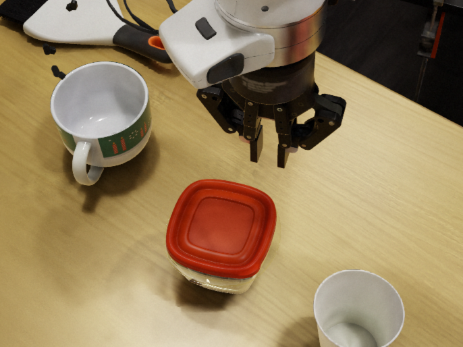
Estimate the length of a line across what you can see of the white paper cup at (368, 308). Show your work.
Real size ≈ 8.8 cm
Edges: (313, 308), (404, 308)
Size in the image = 404 − 313 = 91 px
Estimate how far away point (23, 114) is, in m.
1.107
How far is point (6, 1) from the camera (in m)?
1.201
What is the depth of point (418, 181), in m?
1.009
